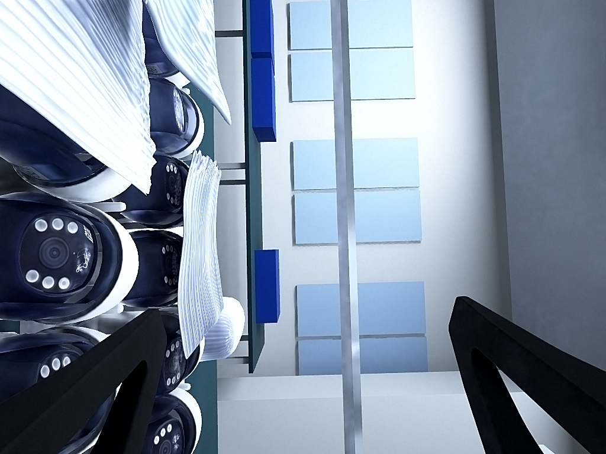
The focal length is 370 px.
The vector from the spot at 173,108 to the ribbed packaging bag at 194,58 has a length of 21.8 centimeters.
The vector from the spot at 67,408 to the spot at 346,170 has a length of 54.0 centimeters.
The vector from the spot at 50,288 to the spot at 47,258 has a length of 2.4 centimeters.
